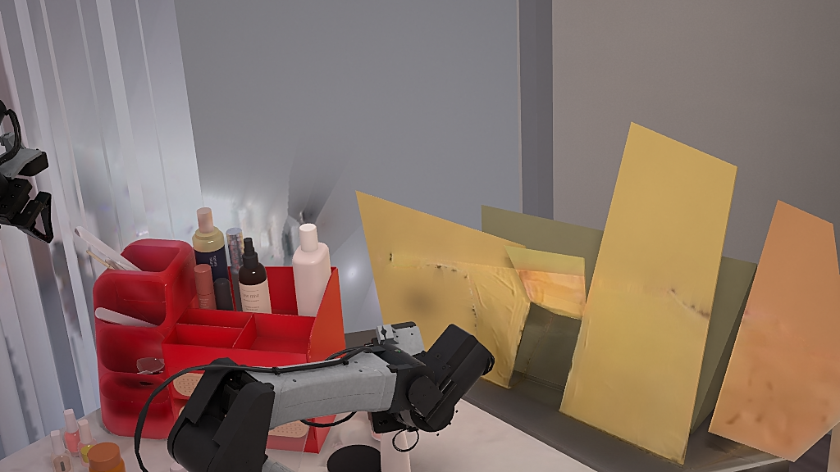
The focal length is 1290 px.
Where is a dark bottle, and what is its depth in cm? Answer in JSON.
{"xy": [252, 288], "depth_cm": 191.0}
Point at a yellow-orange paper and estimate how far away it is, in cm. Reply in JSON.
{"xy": [559, 295], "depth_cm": 215.8}
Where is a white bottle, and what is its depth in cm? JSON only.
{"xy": [314, 271], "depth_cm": 188.0}
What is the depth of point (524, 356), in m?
2.251
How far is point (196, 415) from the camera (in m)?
1.367
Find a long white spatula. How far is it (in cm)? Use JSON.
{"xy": [111, 256], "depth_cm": 194.8}
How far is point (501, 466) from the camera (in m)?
1.859
